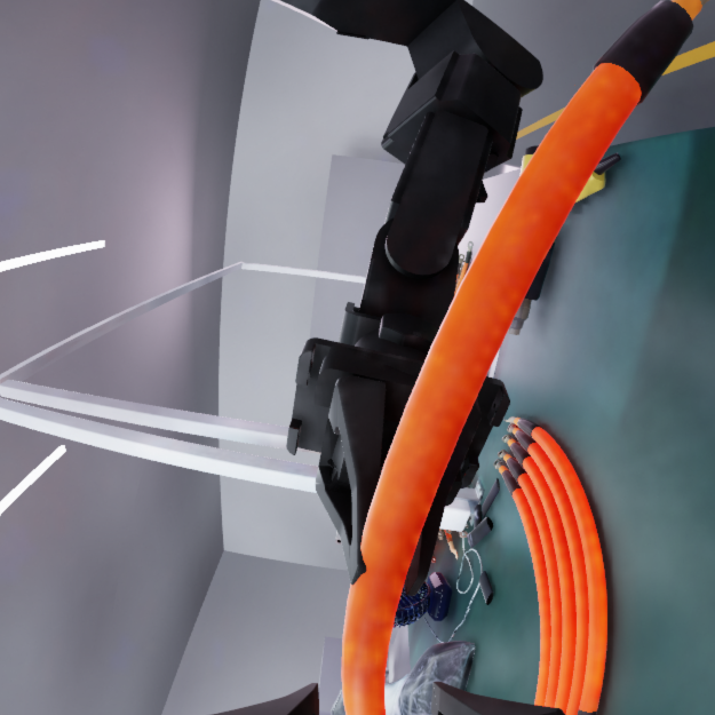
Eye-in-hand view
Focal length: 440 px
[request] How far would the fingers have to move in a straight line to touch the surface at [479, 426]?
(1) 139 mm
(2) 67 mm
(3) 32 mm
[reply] 1
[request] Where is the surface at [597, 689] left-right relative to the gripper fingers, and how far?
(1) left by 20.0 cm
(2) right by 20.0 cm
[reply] 2
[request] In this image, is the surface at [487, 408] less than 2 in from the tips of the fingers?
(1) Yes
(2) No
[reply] 2
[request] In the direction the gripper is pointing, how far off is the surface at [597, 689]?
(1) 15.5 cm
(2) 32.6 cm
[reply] 1
